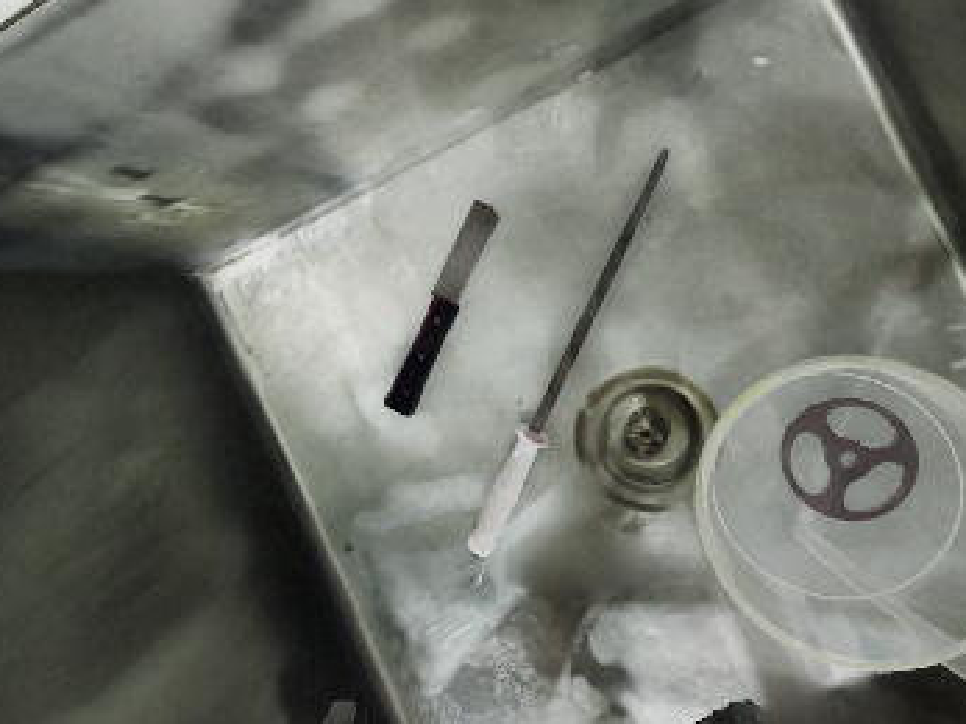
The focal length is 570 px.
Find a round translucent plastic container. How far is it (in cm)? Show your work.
Pixel: (925, 558)
Edges: (868, 356), (868, 671)
Apparent span = 671 - 356 = 315 px
True span ~ 22.5 cm
Distance from the camera = focal length * true span / apparent span = 570 * 22.5 / 315 = 40.7 cm
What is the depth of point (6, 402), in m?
0.339
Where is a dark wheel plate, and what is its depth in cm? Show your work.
Pixel: (822, 499)
Edges: (804, 503), (893, 415)
Apparent span = sqrt((893 - 804)**2 + (503 - 415)**2) = 125 px
True span ~ 9.7 cm
Distance from the camera = focal length * true span / apparent span = 570 * 9.7 / 125 = 44.2 cm
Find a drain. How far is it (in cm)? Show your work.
Pixel: (650, 452)
Edges: (624, 498), (667, 367)
Apparent span = sqrt((667 - 624)**2 + (498 - 367)**2) = 138 px
True span ~ 12.2 cm
Distance from the camera = focal length * true span / apparent span = 570 * 12.2 / 138 = 50.4 cm
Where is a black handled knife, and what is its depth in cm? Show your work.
Pixel: (441, 324)
Edges: (396, 411), (488, 206)
Apparent span = sqrt((488 - 396)**2 + (411 - 206)**2) = 225 px
True span ~ 19.8 cm
Distance from the camera = focal length * true span / apparent span = 570 * 19.8 / 225 = 50.2 cm
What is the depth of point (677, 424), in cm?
52.2
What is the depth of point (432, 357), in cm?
49.8
